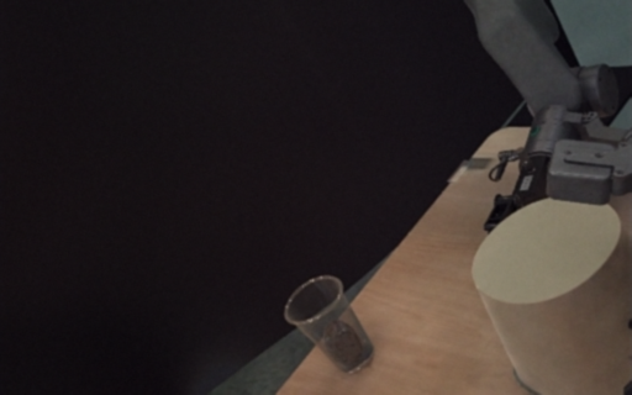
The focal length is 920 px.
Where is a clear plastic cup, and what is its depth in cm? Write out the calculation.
Pixel: (321, 324)
Endpoints: (299, 287), (372, 356)
Size in the image = sqrt((372 - 299)**2 + (356 - 287)**2) = 100 px
Real size ~ 10.9 cm
Depth = focal length * real size / size in the image = 920 * 10.9 / 100 = 100.3 cm
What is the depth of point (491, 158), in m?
1.186
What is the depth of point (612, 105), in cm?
101.3
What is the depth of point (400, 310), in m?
1.043
